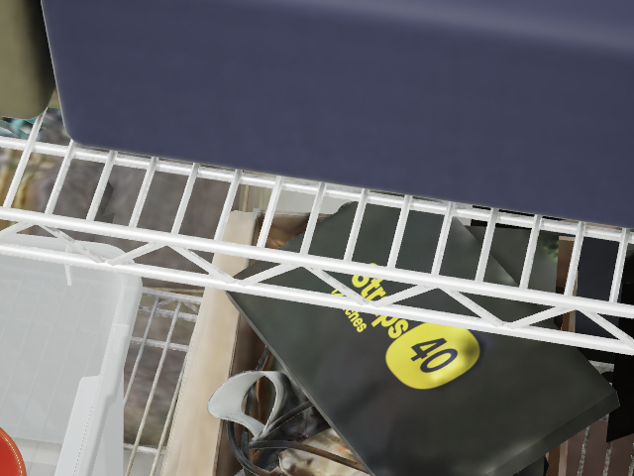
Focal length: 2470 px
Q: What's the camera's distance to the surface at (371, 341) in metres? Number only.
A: 1.764
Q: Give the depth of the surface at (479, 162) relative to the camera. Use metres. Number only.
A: 1.086
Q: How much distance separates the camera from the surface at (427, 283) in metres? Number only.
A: 1.093
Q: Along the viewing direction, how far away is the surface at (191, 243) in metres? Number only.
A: 1.110
